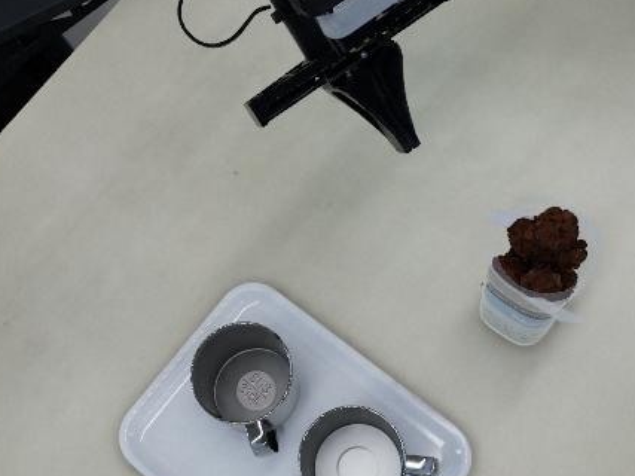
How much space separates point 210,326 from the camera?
0.851 metres

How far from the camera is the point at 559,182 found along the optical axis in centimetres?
87.8

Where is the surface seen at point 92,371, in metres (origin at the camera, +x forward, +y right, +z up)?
(0.859, -0.203, -0.120)

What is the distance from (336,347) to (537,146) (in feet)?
0.880

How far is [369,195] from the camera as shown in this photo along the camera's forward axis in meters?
0.891

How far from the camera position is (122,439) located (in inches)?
32.38

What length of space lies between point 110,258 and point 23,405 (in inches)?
6.07

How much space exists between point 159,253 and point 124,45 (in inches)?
9.11

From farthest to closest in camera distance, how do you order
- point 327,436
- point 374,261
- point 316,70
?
1. point 374,261
2. point 327,436
3. point 316,70

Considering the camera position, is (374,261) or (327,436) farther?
(374,261)

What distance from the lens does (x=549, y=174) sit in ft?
2.893

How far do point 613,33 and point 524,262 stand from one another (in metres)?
0.302

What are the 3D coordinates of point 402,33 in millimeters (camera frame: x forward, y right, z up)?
(946, 84, 203)

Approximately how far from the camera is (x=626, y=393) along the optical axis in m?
0.809

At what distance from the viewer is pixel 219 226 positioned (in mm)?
895

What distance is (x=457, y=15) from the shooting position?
0.947 meters

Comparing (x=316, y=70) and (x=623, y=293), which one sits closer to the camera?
(x=316, y=70)
